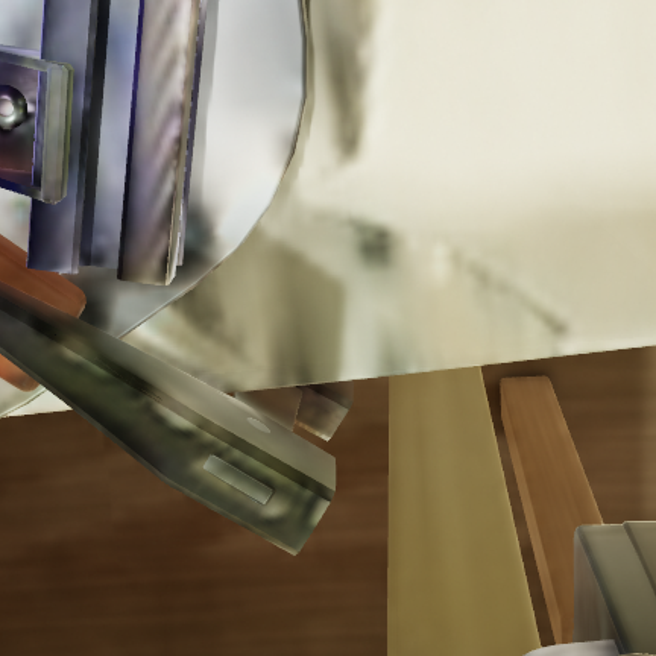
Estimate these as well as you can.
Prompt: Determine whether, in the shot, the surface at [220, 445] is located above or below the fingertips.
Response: above

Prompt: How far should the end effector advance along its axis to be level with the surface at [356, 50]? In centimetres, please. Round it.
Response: 16 cm

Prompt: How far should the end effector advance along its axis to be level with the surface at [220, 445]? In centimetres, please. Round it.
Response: 12 cm

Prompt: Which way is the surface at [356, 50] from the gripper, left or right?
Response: left

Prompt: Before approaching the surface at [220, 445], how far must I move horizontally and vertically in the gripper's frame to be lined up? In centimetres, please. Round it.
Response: 6 cm to the left, then 2 cm down

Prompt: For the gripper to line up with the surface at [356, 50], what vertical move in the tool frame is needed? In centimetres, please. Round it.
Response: 6 cm up

